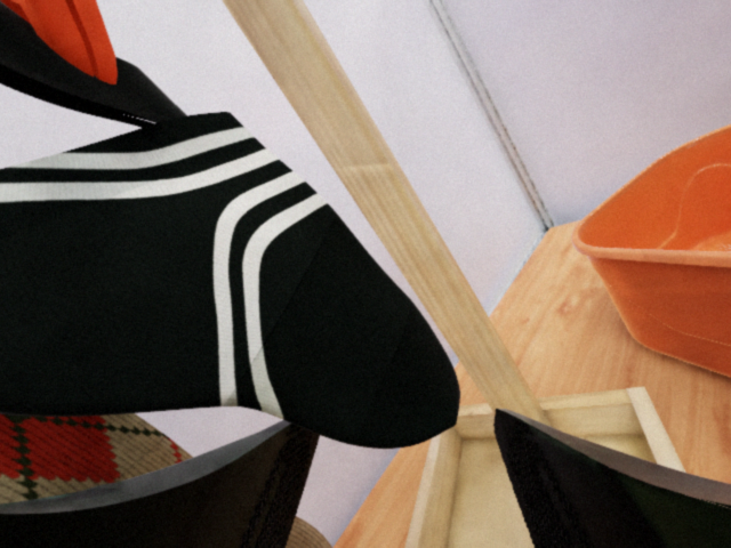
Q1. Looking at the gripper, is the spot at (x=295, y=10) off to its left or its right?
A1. left

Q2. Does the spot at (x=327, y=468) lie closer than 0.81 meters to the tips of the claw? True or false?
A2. true

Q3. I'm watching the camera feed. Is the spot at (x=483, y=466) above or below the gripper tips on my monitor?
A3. below

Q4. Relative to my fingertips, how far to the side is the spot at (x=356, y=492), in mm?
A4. left 68 millimeters

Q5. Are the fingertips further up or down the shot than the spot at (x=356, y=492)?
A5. up

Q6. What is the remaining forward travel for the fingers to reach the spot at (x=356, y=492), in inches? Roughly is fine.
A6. 6 inches

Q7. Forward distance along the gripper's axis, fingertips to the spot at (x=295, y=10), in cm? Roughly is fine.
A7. 16 centimeters

